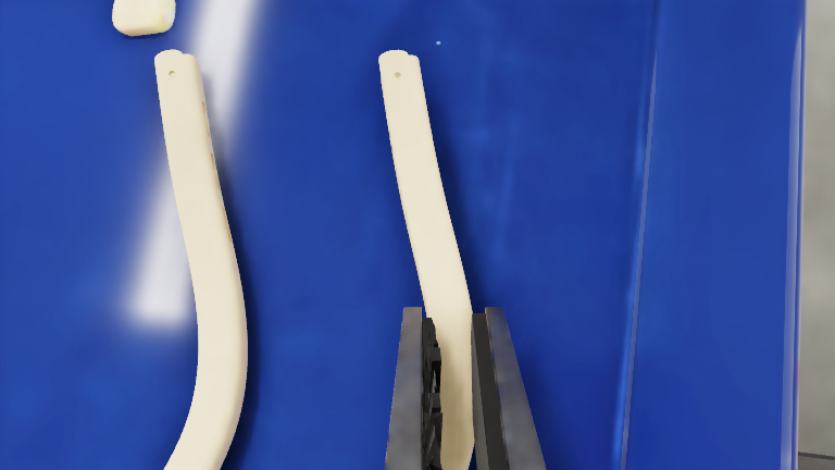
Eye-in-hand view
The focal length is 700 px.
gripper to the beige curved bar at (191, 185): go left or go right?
Easy: left.
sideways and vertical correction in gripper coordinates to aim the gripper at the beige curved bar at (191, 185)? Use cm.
Move the gripper 6.6 cm to the left and 2.1 cm up.
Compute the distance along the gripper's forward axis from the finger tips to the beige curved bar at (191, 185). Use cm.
It's 3.8 cm.
